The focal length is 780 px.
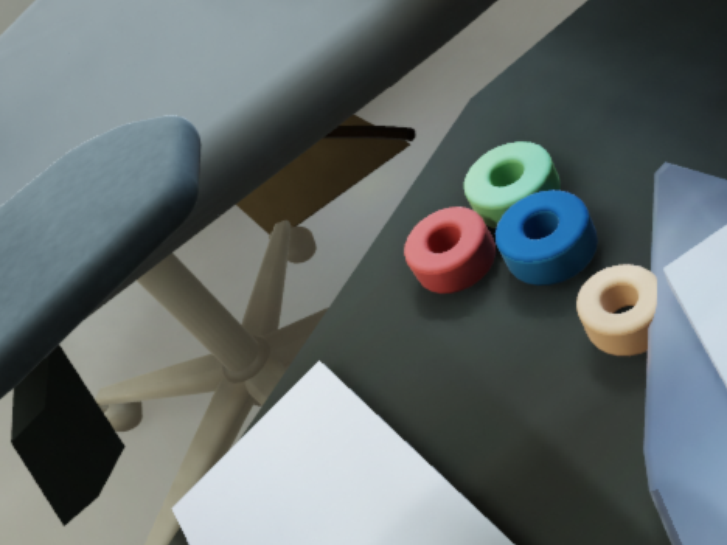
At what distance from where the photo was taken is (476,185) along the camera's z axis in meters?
0.319

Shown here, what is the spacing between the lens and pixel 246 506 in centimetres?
27.9

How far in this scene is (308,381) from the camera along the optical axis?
0.997ft

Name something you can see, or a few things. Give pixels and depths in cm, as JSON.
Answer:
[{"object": "blue ring", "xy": [563, 233], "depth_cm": 27.9}, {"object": "red ring", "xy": [448, 242], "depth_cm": 32.1}]

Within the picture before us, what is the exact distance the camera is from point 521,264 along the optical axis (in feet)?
0.928

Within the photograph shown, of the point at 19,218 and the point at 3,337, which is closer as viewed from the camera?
the point at 3,337

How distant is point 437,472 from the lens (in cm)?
25.2

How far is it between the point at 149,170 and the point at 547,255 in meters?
0.211

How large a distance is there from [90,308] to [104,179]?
0.074 metres

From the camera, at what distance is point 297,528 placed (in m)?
0.264

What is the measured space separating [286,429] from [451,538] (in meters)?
0.082

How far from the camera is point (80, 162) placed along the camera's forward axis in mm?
433

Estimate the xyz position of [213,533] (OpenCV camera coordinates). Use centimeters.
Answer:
(-5.2, 9.1, 27.9)

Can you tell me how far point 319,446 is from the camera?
0.281 metres

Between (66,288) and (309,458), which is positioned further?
(66,288)

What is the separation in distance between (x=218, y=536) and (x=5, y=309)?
16.2cm

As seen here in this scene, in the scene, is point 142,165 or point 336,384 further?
point 142,165

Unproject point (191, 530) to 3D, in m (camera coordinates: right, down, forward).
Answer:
(-0.061, 0.092, 0.284)
